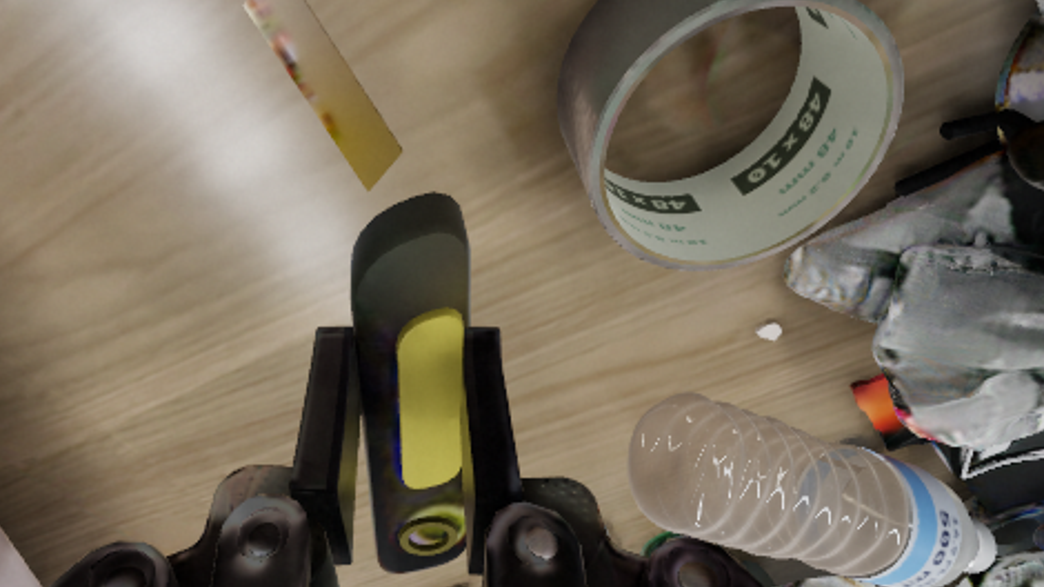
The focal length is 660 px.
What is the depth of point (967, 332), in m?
0.23
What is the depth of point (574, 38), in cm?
20.2
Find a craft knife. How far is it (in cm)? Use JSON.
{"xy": [414, 361], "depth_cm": 11.9}
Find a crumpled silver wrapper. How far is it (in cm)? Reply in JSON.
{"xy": [969, 314], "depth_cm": 22.9}
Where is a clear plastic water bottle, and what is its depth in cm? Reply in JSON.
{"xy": [905, 528], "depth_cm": 29.2}
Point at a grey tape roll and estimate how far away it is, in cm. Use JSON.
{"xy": [769, 187], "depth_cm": 21.4}
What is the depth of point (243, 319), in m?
0.27
